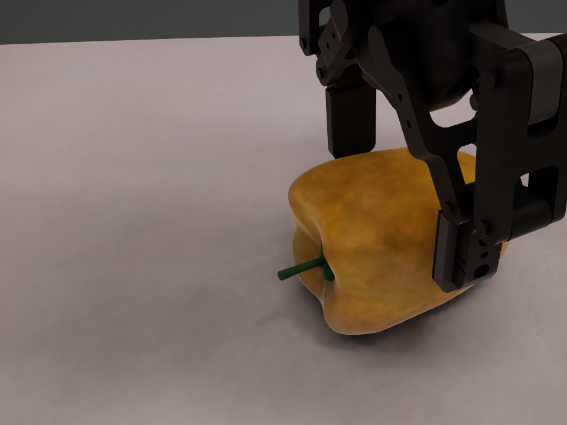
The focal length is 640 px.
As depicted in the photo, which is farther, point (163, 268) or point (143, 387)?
point (163, 268)

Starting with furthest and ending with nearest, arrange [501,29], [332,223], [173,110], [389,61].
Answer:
1. [173,110]
2. [332,223]
3. [389,61]
4. [501,29]

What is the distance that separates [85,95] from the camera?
0.469 metres

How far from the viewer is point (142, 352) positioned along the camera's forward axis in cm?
29.5

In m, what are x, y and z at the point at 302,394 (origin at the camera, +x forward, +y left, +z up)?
(0.272, -0.008, -0.077)

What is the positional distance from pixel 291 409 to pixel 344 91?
0.138m

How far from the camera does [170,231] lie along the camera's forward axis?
354mm

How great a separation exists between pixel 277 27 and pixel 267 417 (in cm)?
202.3

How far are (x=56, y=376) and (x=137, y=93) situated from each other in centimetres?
23.8

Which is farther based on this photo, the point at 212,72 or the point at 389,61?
the point at 212,72

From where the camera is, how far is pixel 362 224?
0.249 metres

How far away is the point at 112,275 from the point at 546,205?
0.221 m

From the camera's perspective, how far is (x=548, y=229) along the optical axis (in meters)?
0.331

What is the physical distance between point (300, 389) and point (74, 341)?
111 millimetres

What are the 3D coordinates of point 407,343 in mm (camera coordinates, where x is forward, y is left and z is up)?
(286, -55, -59)

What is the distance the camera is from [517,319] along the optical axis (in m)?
0.291

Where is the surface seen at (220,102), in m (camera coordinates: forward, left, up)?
(0.447, 0.044, 0.077)

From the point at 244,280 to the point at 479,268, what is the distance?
130 millimetres

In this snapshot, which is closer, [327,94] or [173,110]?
[327,94]

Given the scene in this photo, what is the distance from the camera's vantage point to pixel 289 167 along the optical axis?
1.269 feet

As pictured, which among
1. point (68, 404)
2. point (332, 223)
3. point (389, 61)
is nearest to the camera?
point (389, 61)

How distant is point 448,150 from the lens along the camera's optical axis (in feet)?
0.666

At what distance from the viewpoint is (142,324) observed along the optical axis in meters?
0.307
